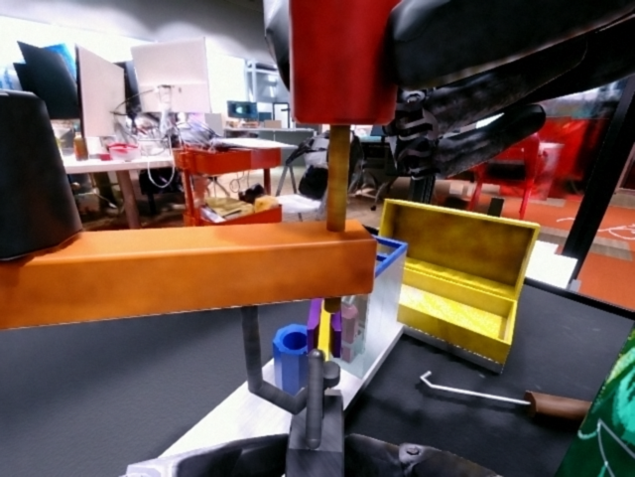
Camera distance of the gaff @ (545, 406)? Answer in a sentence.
The distance from the camera to the gaff @ (545, 406) is 19.0 centimetres.

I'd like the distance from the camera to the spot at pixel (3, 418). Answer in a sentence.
The estimated depth of the spot at pixel (3, 418) from the camera is 19.1 centimetres.

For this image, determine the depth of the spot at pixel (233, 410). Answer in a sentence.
The spot at pixel (233, 410) sits 18.5 centimetres from the camera.

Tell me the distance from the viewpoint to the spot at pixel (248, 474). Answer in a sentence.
The spot at pixel (248, 474) has a depth from the camera of 7.1 centimetres.

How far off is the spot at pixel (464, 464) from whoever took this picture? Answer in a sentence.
From where the picture was taken, the spot at pixel (464, 464) is about 6.4 centimetres away.

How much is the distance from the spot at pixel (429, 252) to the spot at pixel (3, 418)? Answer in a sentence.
The spot at pixel (429, 252) and the spot at pixel (3, 418) are 39.4 centimetres apart.

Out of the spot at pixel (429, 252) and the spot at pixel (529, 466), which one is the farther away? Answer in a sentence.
For the spot at pixel (429, 252) versus the spot at pixel (529, 466), the deeper object is the spot at pixel (429, 252).

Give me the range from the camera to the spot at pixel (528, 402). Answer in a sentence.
The camera sees the spot at pixel (528, 402) at a depth of 19.7 centimetres.

